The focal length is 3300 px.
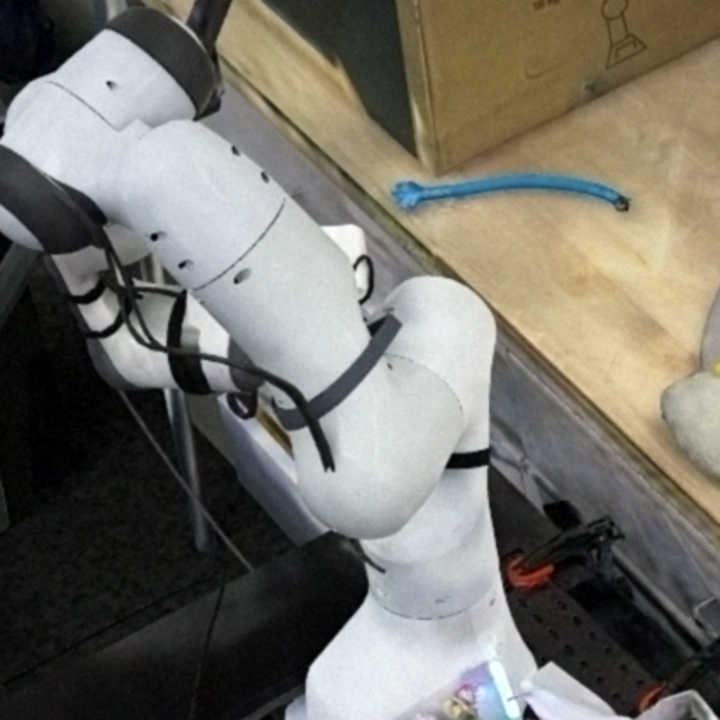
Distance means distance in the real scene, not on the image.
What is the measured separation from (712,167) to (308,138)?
0.427 meters

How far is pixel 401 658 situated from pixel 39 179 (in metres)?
0.521

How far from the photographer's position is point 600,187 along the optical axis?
10.576ft

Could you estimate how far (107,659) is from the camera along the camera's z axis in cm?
303.0

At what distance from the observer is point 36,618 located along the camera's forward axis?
164.93 inches

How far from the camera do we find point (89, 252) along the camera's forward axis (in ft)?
9.130

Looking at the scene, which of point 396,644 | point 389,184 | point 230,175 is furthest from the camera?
point 389,184

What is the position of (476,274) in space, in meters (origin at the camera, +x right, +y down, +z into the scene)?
(0.112, -0.083, 3.174)

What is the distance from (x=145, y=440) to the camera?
14.495ft

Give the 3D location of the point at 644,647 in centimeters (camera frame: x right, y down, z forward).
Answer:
(25.3, 25.6, 292.8)

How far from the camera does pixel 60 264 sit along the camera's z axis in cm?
285.8

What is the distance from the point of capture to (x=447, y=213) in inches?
128.04

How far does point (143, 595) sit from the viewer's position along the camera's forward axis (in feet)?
13.746

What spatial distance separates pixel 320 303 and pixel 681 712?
0.511 meters

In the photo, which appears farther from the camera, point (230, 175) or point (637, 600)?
point (637, 600)

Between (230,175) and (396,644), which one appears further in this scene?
(396,644)

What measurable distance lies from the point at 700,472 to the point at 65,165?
2.242 ft
